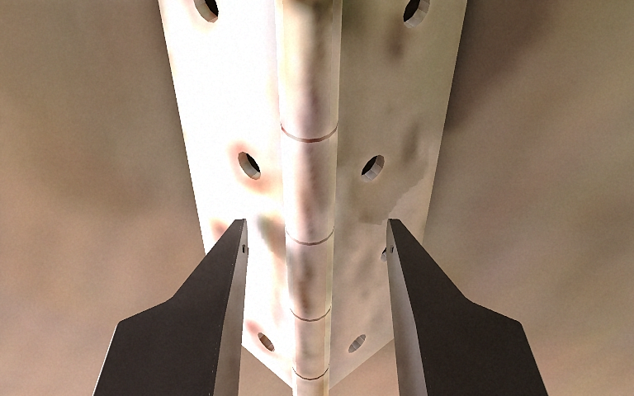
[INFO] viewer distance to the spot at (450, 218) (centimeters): 13.0
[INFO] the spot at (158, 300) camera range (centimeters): 15.0
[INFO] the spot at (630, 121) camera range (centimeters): 11.2
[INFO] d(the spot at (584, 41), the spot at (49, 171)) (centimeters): 9.6
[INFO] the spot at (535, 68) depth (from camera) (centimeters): 10.5
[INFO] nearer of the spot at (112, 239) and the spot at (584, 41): spot at (584, 41)
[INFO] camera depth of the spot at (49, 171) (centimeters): 12.1
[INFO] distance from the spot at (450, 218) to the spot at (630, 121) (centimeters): 3.7
